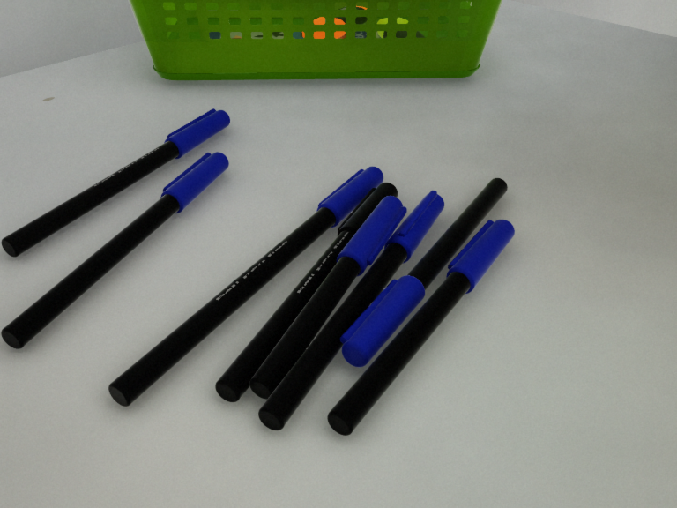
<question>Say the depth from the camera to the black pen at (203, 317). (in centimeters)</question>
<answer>24</answer>
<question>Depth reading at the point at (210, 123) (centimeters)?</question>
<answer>37</answer>
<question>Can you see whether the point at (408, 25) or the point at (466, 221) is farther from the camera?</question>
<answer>point at (408, 25)</answer>
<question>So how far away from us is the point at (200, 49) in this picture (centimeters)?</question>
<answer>43</answer>
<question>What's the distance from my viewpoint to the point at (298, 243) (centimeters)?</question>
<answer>28</answer>
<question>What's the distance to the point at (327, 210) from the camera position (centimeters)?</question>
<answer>30</answer>
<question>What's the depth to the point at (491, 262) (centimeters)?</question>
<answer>27</answer>
